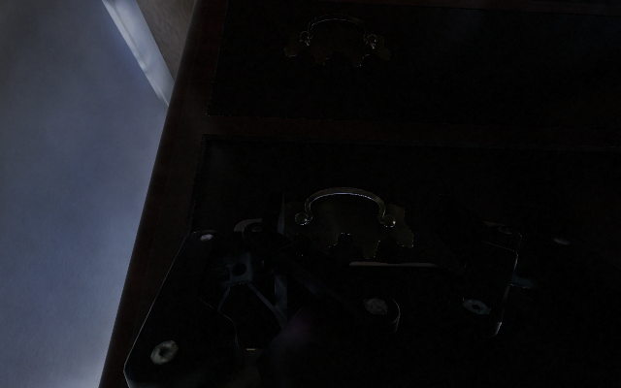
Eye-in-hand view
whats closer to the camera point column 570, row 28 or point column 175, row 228 Point column 175, row 228 is closest.
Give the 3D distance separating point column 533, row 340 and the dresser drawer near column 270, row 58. approx 26.3 cm
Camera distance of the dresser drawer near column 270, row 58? Looks like 25.8 cm.
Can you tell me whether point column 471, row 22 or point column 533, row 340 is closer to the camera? Point column 533, row 340, by the look of it.
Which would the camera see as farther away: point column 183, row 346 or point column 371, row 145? point column 371, row 145
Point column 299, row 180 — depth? 21.8 cm or so.
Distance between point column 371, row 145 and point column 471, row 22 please That's roughly 18.5 cm.
